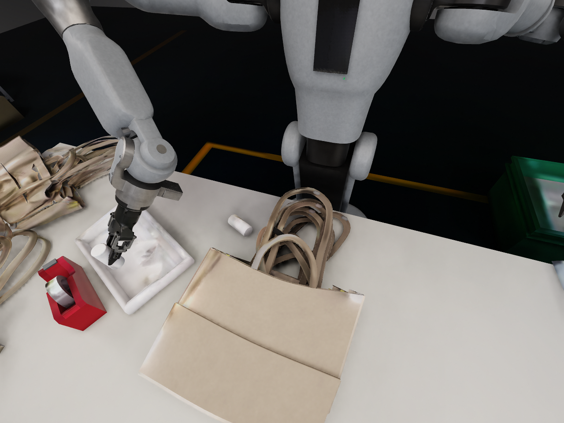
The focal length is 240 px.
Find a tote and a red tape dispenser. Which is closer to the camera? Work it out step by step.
Tote: at (252, 330), depth ≈ 47.6 cm
Red tape dispenser: at (79, 302), depth ≈ 55.2 cm
Comparison: 47.6 < 55.2
Closer to the camera: tote
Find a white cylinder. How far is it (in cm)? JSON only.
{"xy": [102, 253], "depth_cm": 56.4}
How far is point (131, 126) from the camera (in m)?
0.452
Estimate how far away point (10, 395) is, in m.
0.521
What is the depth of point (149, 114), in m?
0.465
